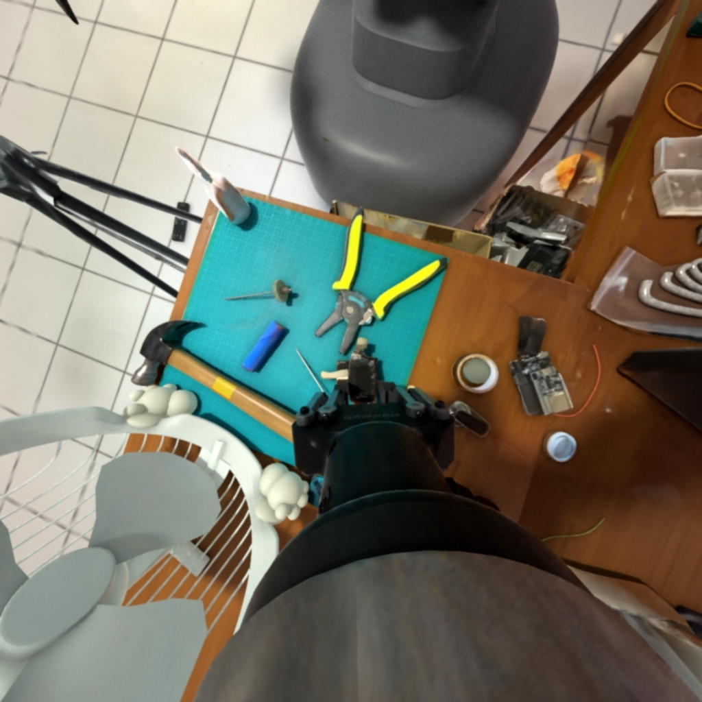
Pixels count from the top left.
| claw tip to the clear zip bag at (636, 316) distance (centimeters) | 31.7 |
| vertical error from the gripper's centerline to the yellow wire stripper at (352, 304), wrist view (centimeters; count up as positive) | +9.1 |
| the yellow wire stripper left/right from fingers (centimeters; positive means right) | -1.2 |
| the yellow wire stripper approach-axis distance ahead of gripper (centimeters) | 2.4 |
